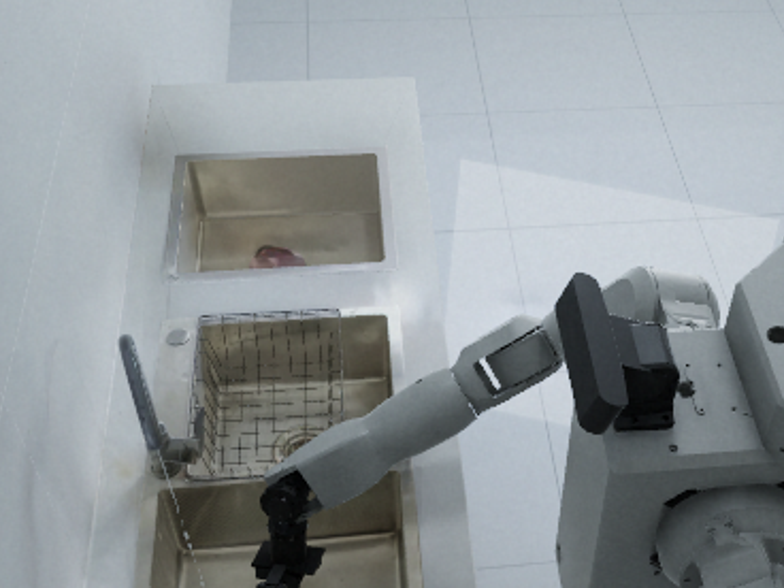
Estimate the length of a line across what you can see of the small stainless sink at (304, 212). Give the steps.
Physical span ~ 44.2 cm
Edge pixels: (168, 218), (393, 209)
Span in the image = sqrt((393 - 168)**2 + (218 - 209)**2) = 225 px
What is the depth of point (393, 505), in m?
1.915
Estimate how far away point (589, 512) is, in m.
1.223
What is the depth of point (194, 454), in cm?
177.2
